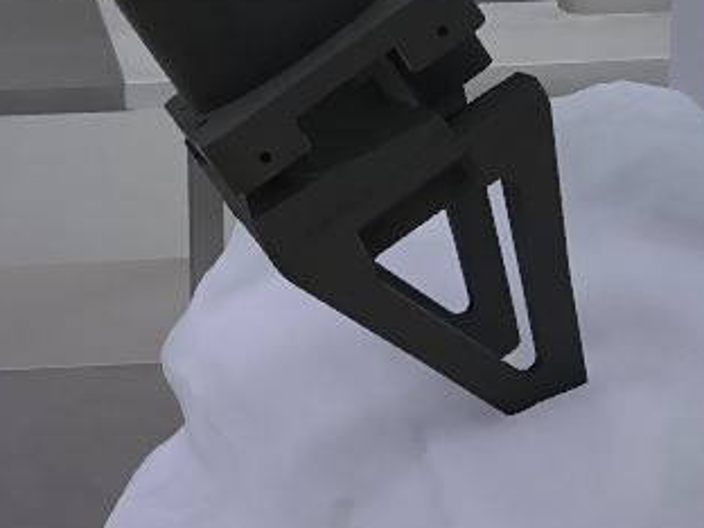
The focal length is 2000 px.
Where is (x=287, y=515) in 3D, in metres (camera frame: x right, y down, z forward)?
(-0.016, 0.063, 0.501)

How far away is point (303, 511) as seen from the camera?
0.492 meters

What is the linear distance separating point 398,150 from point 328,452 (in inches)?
4.21

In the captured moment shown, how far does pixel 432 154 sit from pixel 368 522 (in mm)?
88

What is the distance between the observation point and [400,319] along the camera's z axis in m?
0.435

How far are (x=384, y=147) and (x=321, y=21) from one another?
0.037 metres

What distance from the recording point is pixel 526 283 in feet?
1.464

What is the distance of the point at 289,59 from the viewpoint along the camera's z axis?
1.436 feet

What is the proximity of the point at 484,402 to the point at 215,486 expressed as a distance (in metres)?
0.111

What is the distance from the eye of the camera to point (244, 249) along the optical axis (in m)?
0.639

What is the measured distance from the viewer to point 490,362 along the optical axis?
1.468 feet

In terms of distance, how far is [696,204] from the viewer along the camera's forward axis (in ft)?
2.036

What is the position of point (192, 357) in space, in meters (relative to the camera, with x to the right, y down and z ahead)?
(-0.047, 0.028, 0.589)

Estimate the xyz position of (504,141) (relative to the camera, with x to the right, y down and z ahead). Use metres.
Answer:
(0.032, -0.026, 0.424)

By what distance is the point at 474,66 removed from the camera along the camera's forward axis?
45.5cm

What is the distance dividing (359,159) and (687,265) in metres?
0.204

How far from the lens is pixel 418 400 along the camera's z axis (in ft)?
1.616
